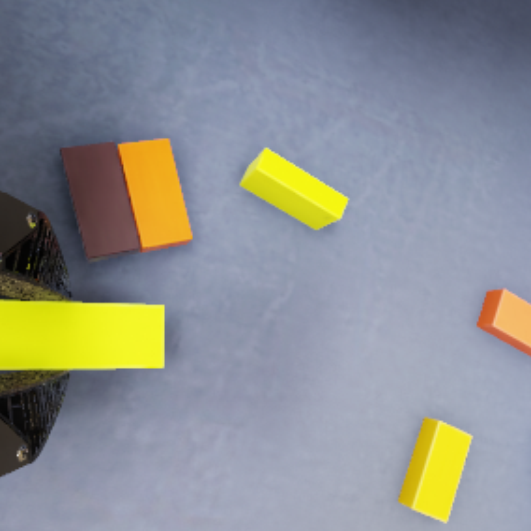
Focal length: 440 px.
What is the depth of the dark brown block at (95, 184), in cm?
22.9
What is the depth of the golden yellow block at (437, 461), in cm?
27.3
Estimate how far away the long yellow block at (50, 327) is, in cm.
18.4
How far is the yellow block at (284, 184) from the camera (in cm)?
24.9
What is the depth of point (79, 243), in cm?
23.9
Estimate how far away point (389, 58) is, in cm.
30.7
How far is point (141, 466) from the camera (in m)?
0.240
